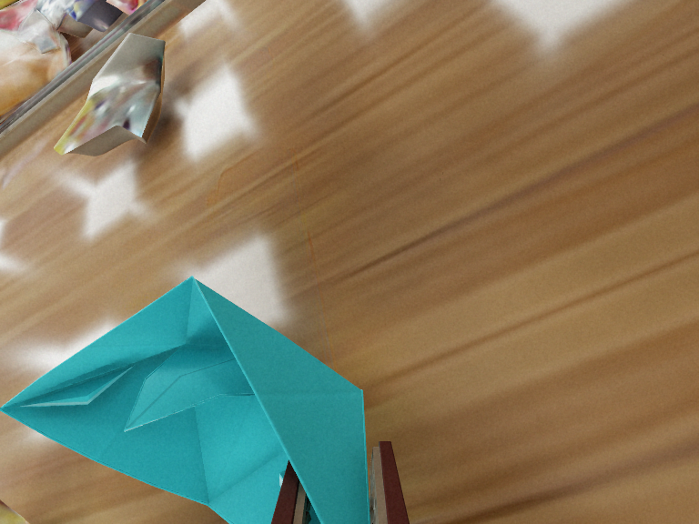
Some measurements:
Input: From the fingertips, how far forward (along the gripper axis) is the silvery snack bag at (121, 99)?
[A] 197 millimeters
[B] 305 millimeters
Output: B
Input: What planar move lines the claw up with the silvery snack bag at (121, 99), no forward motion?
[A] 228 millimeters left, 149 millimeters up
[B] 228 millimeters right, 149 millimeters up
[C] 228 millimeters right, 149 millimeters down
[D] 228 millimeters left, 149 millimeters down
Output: A
